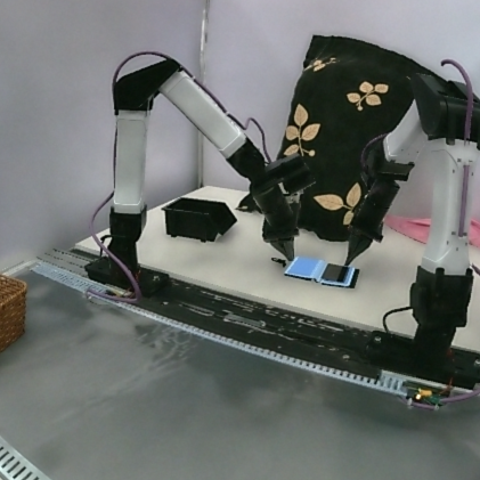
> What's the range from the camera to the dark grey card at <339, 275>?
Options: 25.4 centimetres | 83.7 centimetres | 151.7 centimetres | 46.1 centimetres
83.7 centimetres
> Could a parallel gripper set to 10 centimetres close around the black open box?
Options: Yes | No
No
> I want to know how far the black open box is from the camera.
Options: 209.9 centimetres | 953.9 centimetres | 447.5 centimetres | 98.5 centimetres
98.5 centimetres
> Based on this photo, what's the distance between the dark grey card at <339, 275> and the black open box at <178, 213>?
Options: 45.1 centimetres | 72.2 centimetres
45.1 centimetres
